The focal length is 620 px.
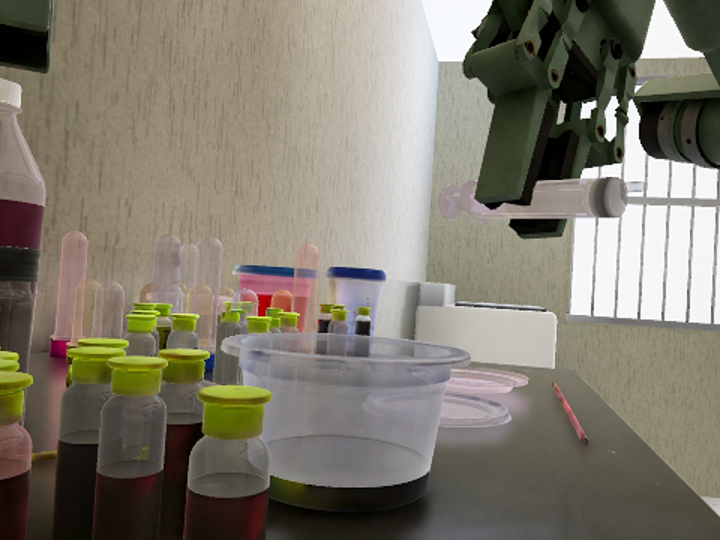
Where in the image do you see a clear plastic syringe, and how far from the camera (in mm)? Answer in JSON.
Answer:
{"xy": [578, 195], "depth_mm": 251}

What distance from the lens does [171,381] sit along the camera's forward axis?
0.198m

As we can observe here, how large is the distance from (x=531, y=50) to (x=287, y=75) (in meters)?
1.038

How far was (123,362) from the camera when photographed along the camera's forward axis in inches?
6.84

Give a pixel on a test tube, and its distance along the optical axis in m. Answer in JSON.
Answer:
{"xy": [111, 302], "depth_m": 0.515}

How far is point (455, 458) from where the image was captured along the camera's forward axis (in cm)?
31.4

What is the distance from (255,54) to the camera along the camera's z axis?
3.544ft

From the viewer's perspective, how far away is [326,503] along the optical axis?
0.748ft

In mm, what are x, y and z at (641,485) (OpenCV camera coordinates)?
(130, 99, 286)

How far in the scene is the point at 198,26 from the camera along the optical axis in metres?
0.883

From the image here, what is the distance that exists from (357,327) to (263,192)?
0.521 metres

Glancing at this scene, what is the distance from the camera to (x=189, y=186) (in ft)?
2.898

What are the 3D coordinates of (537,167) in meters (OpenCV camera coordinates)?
(0.077, -0.045, 0.271)

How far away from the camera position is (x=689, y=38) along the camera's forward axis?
479mm

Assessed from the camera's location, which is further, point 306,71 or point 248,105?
point 306,71

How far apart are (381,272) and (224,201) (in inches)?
14.67

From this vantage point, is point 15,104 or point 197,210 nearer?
point 15,104

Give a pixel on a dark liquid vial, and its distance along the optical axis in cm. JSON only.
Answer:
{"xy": [222, 453], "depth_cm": 13.2}

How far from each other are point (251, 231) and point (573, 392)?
69.2 centimetres

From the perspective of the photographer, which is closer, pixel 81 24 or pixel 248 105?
pixel 81 24
